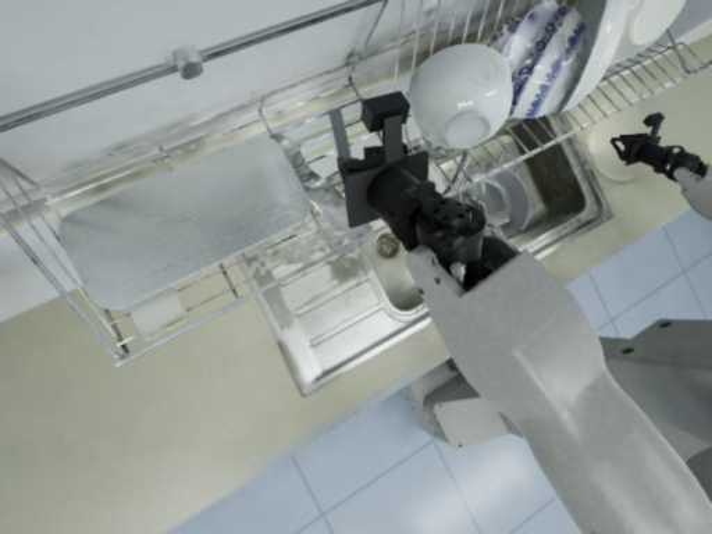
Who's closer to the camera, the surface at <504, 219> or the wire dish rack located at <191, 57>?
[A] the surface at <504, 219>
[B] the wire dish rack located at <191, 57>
B
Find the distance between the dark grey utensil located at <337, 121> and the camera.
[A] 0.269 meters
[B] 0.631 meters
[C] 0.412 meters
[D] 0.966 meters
B
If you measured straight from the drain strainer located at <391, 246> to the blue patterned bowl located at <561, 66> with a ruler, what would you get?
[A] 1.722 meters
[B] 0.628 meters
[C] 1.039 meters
C
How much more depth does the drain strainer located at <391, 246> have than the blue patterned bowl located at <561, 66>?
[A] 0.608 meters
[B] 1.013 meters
B
